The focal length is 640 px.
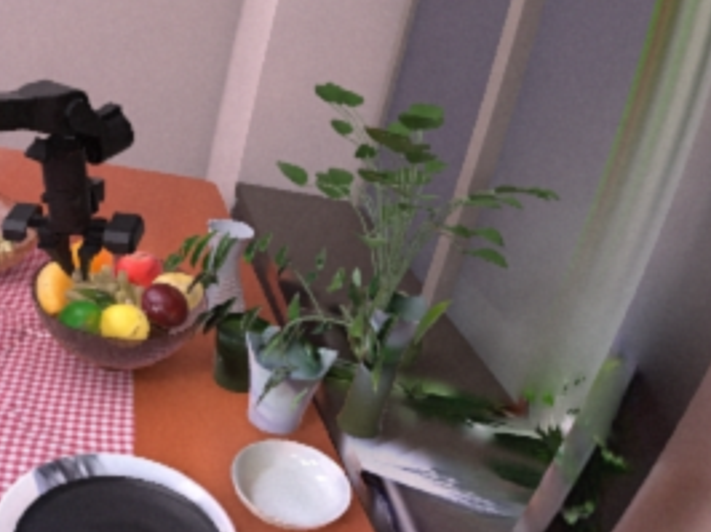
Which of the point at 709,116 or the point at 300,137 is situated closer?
the point at 709,116

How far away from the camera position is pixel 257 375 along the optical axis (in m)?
0.808

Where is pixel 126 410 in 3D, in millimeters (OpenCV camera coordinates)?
(-303, 196, 799)

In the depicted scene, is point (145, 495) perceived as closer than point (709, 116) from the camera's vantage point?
No

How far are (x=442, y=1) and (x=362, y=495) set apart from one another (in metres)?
1.216

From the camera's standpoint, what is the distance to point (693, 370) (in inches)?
20.98

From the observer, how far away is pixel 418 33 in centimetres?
162.8

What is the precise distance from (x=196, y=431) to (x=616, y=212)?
2.213ft

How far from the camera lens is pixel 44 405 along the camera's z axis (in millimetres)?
751

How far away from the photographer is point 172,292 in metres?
0.830

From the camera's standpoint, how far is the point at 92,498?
623 mm

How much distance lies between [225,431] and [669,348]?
0.561 m

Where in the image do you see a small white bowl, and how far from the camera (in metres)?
(279, 471), 0.772 metres

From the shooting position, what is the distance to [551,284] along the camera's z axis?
102.5 centimetres

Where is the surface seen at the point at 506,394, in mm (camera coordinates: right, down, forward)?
(268, 228, 1095)

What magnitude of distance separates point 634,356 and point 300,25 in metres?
1.353

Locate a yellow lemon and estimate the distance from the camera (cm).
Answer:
(132, 327), 76.4 cm

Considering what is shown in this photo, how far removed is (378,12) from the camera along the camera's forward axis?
168.2 cm

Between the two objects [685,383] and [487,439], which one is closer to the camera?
[685,383]
